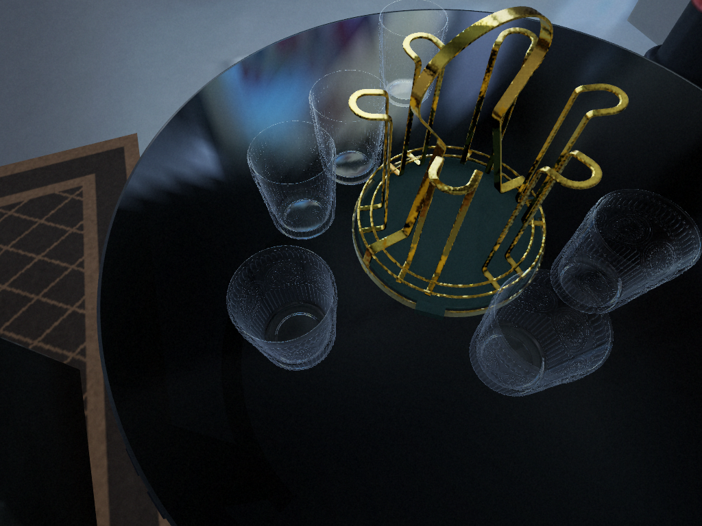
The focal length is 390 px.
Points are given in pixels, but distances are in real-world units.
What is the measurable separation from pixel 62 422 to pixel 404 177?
67.9 cm

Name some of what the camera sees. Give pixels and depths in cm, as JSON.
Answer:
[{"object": "clear glass", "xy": [284, 318], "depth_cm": 36.5}, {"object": "gold cup stand", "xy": [446, 233], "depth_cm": 41.3}]

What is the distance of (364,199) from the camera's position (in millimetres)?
425

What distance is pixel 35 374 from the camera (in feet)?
2.075

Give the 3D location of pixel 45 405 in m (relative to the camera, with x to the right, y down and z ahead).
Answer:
(-0.488, 0.228, 0.627)

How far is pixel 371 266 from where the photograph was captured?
0.385 meters

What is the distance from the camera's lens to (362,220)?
1.377 ft

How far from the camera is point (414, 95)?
9.49 inches

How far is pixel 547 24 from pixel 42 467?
2.607 ft

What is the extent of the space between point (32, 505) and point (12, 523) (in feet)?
0.133

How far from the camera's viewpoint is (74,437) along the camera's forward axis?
0.665 meters

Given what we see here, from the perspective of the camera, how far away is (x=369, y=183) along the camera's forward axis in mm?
437

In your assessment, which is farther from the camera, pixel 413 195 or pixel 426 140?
pixel 413 195

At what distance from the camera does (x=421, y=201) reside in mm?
336

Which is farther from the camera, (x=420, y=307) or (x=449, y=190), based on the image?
(x=420, y=307)

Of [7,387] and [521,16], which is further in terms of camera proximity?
[7,387]

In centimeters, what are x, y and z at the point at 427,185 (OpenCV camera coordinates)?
(6.3, -6.4, 32.3)

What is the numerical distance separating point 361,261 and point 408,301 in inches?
2.45
